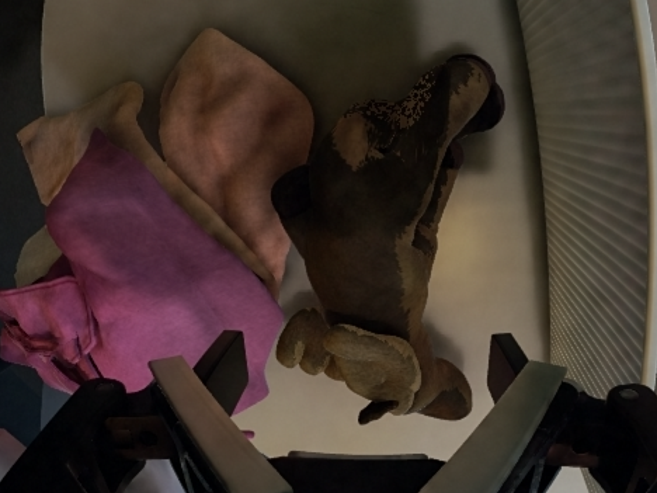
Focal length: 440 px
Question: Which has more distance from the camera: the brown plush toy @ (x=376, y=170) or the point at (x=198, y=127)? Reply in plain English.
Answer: Looking at the point at (x=198, y=127) and the brown plush toy @ (x=376, y=170), the one further back is the point at (x=198, y=127).

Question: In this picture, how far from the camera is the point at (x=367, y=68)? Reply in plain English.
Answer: In camera coordinates, the point at (x=367, y=68) has a depth of 25.2 centimeters.

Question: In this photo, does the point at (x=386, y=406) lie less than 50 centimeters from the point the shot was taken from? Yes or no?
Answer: yes

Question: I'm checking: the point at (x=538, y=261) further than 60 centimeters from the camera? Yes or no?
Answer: no

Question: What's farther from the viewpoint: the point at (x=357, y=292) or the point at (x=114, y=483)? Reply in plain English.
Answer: Between the point at (x=357, y=292) and the point at (x=114, y=483), the one lying at greater depth is the point at (x=357, y=292).

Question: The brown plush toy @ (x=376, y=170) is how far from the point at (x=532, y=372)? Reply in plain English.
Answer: The straight-line distance between the point at (x=532, y=372) and the brown plush toy @ (x=376, y=170) is 12.9 centimeters.

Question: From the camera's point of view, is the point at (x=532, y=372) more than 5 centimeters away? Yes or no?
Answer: yes

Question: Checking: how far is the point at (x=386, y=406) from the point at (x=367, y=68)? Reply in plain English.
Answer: The point at (x=367, y=68) lies at a distance from the point at (x=386, y=406) of about 19.4 centimeters.

